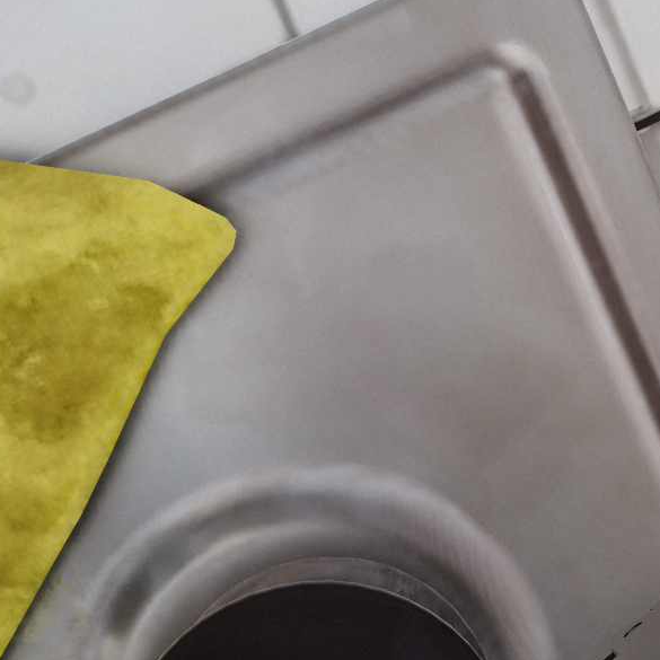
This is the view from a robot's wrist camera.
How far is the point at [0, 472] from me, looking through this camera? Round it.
0.21 meters
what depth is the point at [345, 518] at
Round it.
0.21 meters
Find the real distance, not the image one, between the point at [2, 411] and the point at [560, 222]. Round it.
0.13 meters
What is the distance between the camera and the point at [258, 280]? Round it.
0.22 meters
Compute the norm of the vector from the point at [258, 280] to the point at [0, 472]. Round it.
0.07 meters
